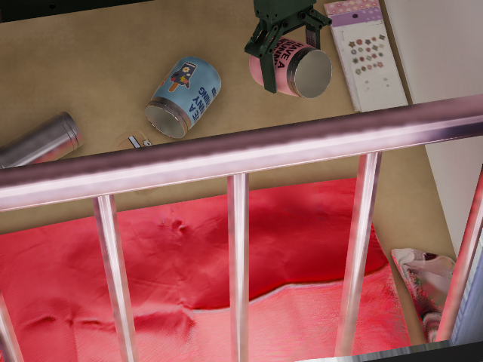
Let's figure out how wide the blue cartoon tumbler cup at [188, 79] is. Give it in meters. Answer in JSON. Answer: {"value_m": 0.08}
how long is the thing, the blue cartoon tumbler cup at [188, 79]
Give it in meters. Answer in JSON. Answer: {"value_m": 0.14}
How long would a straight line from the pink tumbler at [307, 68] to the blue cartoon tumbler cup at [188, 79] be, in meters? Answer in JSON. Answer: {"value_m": 0.19}
